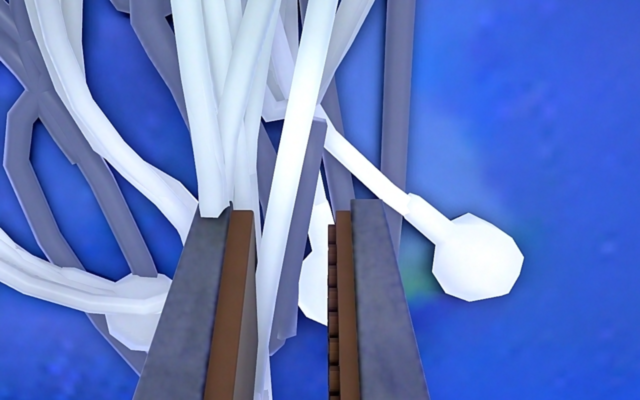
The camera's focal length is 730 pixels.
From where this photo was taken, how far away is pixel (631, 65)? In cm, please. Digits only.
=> 12.4
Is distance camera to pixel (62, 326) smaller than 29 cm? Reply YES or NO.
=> YES.
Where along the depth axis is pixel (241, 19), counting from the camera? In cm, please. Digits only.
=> 9.3
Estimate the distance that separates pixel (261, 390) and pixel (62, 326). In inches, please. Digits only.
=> 2.2
